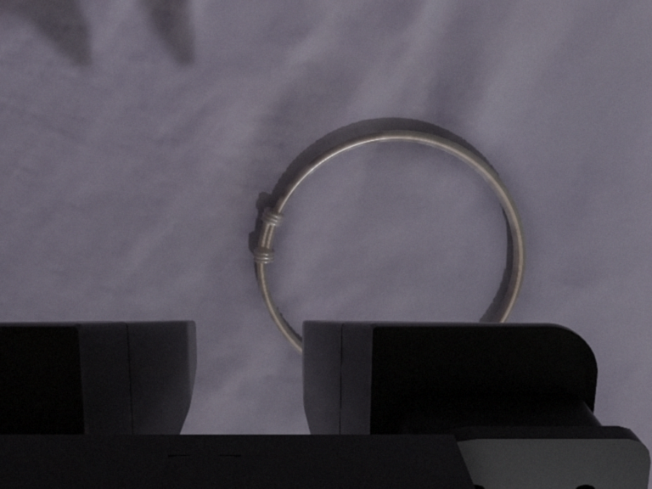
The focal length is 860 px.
- Let me know the depth of the thin metal bangle located at 515,287.
A) 240 millimetres B) 31 millimetres C) 121 millimetres D) 61 millimetres
- A
- Let me know the depth of the surface at 445,129.
A) 429 millimetres B) 232 millimetres C) 126 millimetres
- B
- Let me know the depth of the surface at 108,135.
A) 119 millimetres B) 228 millimetres
- B
